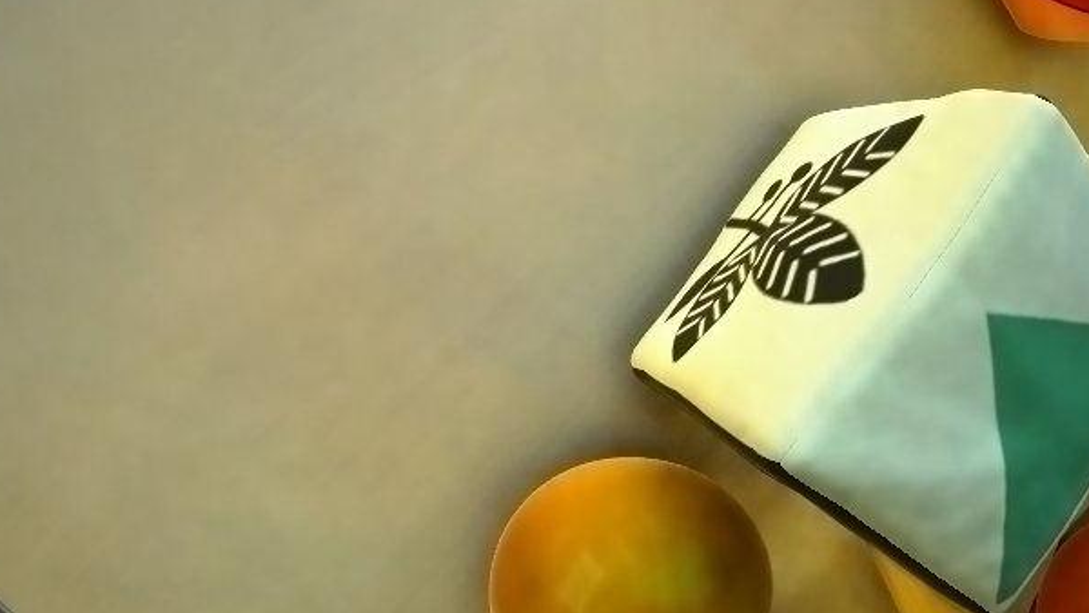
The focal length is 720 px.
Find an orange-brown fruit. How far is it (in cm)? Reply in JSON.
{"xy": [590, 597], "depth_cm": 13.2}
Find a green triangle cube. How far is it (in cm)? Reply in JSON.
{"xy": [984, 294], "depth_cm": 9.8}
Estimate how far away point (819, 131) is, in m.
0.144
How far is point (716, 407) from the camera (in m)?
0.118
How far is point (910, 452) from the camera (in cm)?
10.4
